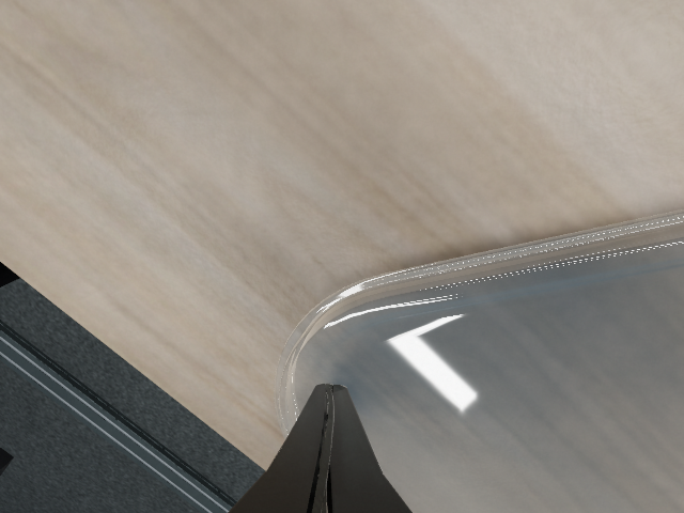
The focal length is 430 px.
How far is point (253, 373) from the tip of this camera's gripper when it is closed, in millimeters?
22

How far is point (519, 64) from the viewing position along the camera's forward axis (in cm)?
7.3

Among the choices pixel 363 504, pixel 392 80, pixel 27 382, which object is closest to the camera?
pixel 363 504

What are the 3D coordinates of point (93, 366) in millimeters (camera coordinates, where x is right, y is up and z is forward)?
(-548, -242, 946)

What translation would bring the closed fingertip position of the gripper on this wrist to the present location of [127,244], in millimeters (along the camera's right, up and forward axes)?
(-47, 38, 3)

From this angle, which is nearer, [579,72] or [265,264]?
[579,72]

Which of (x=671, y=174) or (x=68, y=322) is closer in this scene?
(x=671, y=174)

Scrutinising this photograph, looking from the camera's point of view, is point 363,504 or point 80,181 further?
point 80,181

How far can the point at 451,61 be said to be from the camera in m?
0.07

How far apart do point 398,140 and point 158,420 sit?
41.87 inches

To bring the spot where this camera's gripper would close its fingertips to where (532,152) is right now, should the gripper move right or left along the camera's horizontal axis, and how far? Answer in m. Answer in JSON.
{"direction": "right", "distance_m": 0.038}

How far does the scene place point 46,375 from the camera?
0.95 metres

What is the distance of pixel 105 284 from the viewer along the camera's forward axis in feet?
0.35

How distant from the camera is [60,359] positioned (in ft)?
3.14

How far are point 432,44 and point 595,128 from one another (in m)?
0.03

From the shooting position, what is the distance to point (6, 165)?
0.322 ft

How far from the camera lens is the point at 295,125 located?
0.08 m

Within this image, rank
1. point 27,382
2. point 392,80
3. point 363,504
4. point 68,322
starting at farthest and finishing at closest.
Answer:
1. point 27,382
2. point 68,322
3. point 392,80
4. point 363,504

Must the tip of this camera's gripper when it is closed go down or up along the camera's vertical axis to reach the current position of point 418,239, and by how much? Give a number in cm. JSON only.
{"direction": "up", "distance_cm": 3.8}

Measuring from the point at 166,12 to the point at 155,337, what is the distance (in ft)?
0.24

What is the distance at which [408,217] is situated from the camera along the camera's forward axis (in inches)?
3.39

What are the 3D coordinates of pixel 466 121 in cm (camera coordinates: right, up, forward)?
(2.3, 2.5, 7.8)

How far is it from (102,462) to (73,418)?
0.14m

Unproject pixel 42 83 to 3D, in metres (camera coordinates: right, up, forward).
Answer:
(-0.063, 0.036, 0.089)

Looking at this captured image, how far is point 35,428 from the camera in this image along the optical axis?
1.06 m

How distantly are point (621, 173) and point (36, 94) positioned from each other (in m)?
0.12

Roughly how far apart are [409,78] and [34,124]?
0.08 metres
